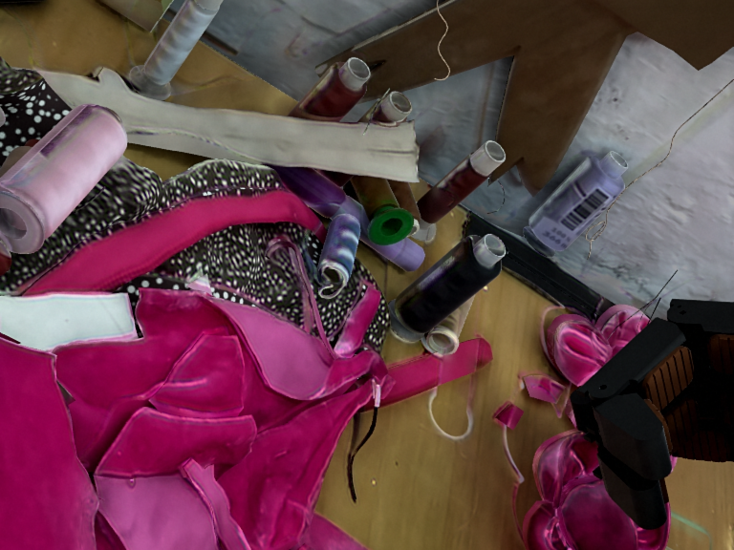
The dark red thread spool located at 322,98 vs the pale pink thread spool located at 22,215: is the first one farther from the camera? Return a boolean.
true
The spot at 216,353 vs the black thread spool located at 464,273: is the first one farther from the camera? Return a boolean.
false
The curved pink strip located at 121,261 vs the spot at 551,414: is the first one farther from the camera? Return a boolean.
false
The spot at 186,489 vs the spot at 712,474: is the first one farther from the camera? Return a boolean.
false
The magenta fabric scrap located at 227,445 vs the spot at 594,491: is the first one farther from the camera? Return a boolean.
false
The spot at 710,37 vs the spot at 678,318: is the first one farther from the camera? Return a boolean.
true
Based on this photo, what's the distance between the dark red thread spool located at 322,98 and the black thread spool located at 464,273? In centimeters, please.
Somewhere around 9.6 centimetres.
